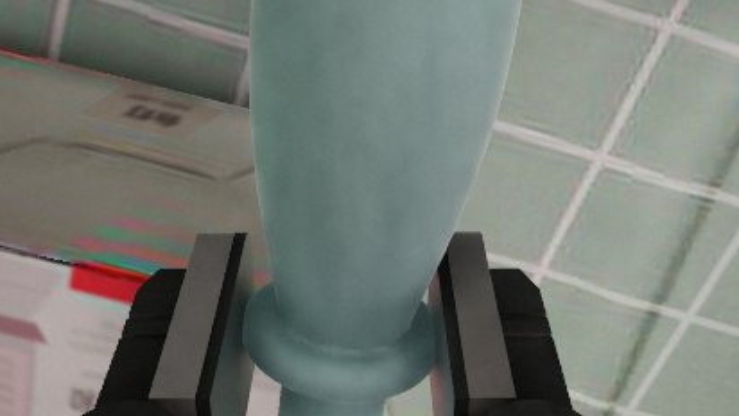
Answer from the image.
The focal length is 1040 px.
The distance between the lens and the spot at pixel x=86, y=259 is 19.7 centimeters.
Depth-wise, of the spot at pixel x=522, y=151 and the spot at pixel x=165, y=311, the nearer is the spot at pixel x=165, y=311.
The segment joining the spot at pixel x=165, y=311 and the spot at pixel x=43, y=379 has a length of 9.2 centimeters.
